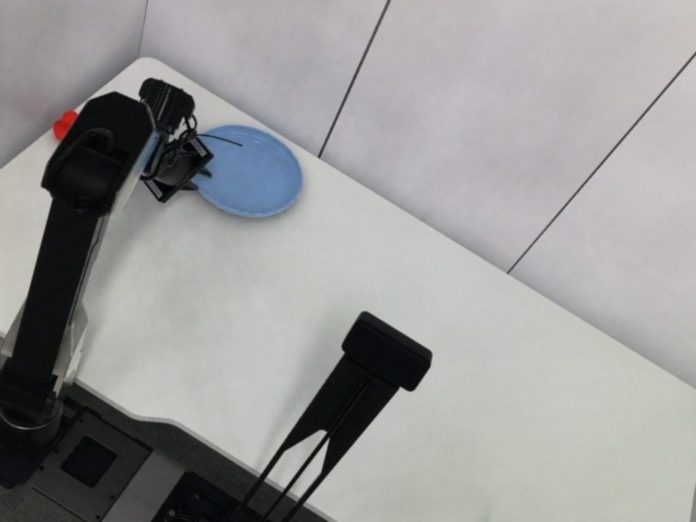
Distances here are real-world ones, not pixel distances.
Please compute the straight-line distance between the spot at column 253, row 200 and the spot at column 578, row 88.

About 0.54 m.

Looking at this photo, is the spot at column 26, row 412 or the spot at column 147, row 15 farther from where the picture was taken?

The spot at column 147, row 15.

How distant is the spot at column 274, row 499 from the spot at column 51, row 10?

About 1.18 m.

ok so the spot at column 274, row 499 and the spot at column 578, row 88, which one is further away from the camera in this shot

The spot at column 274, row 499.

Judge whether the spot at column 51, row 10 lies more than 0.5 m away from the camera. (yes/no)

Yes.

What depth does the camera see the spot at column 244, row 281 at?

About 1.23 m.

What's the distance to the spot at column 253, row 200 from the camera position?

About 1.33 m.

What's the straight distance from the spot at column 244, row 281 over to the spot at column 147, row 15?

About 0.54 m.

